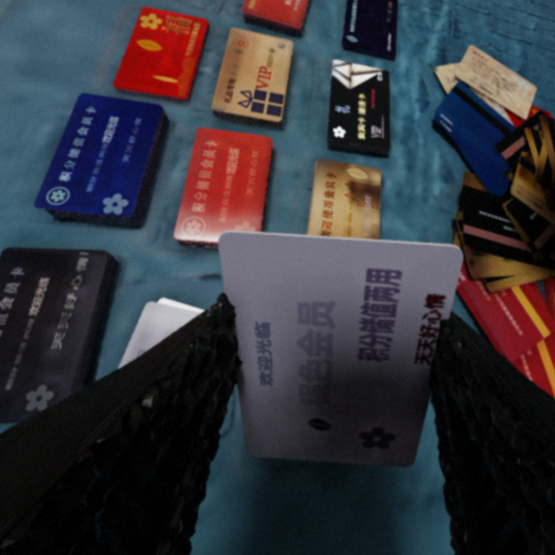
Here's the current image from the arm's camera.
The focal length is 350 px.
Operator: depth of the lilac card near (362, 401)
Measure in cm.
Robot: around 10.7 centimetres
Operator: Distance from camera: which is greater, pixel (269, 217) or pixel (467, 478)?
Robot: pixel (269, 217)
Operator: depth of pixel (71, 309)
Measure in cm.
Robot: around 23.5 centimetres
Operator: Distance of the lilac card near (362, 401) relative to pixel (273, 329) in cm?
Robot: around 3.5 centimetres
